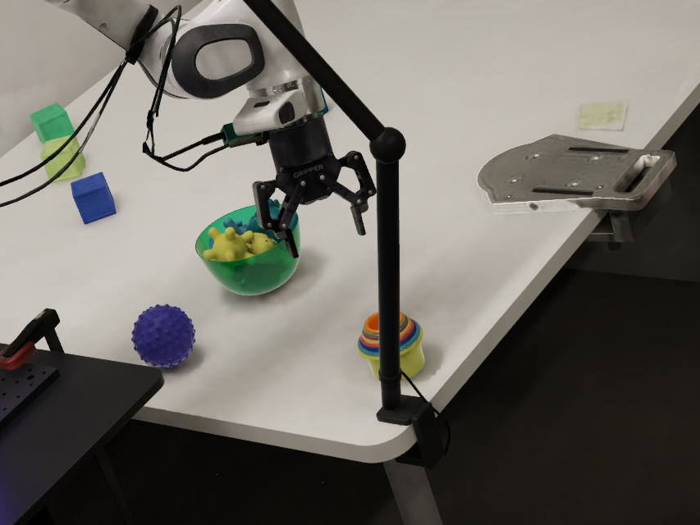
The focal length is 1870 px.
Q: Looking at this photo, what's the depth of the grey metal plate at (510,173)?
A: Approx. 8.8 ft.
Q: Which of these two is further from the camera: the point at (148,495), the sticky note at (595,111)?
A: The point at (148,495).
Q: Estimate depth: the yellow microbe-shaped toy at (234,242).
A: Approx. 8.4 ft.
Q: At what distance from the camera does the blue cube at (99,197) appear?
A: Approx. 9.7 ft.
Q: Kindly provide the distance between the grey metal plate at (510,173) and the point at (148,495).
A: Approx. 3.5 ft.
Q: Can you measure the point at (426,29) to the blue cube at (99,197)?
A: Approx. 2.2 ft.
